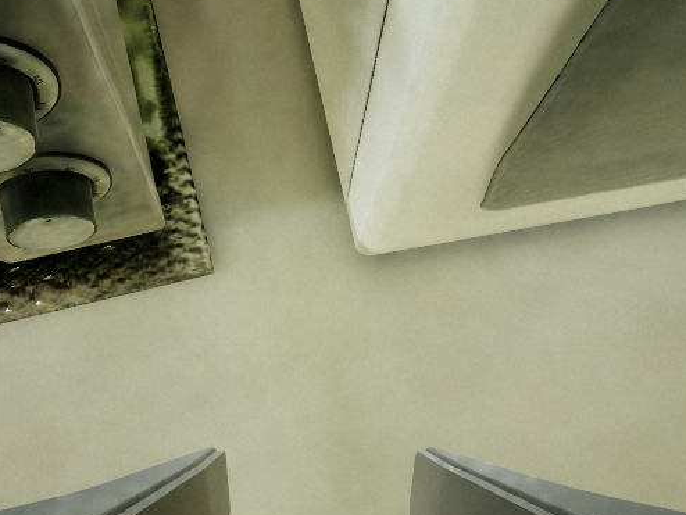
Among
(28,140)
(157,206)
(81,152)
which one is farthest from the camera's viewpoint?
(157,206)

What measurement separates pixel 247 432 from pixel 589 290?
171 mm

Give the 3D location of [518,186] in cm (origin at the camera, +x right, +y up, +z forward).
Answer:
(6.2, 2.5, 26.0)

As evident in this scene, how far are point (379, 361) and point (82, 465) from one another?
0.137 meters

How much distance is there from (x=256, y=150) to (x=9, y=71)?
0.184 m

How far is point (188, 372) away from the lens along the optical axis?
1.052 ft

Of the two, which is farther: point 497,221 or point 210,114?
point 210,114

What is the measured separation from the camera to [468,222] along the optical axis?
0.296 meters

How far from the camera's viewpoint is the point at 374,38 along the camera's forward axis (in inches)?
8.59

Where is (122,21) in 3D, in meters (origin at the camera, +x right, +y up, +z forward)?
(-0.114, 0.123, 0.374)

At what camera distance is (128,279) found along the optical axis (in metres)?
0.331

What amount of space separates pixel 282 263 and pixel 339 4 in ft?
0.410

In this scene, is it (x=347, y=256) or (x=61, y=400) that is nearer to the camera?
(x=61, y=400)

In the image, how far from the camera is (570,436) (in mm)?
324

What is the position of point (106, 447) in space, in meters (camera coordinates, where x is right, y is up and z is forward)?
(-0.102, -0.082, 0.308)

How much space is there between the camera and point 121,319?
326mm

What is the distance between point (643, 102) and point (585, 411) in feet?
0.536

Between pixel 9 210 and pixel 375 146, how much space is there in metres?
0.120

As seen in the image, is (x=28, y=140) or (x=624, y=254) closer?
(x=28, y=140)

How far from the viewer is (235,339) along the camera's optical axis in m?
0.327

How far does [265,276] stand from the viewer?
338mm

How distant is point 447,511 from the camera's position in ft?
0.235

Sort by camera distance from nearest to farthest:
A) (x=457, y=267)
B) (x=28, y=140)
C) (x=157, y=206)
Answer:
1. (x=28, y=140)
2. (x=157, y=206)
3. (x=457, y=267)
